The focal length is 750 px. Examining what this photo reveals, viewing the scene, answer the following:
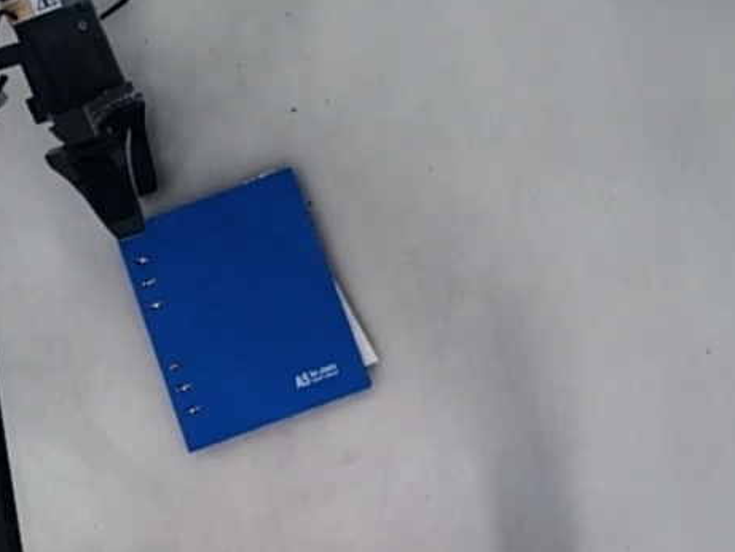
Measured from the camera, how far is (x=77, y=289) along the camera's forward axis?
0.604m

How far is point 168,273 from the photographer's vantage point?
1.921 feet

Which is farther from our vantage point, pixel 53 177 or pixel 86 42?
pixel 53 177

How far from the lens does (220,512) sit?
583 mm

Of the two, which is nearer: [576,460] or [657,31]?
[576,460]

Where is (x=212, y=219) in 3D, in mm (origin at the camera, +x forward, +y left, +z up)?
(594, 125, 45)

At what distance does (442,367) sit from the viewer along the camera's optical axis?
597mm

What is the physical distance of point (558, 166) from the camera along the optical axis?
24.24 inches

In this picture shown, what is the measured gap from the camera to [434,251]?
1.994 feet

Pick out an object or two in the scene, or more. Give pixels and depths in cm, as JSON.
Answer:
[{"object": "blue binder", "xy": [257, 279], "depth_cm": 58.9}]

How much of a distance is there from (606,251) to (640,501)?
0.636ft

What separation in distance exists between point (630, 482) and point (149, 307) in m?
0.398

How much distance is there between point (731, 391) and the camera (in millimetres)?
595

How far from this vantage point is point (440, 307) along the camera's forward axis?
603 millimetres

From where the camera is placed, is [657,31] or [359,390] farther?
[657,31]

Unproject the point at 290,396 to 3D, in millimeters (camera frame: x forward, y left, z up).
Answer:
(578, 60, -94)

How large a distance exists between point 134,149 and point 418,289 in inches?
10.02

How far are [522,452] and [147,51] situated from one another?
1.482ft
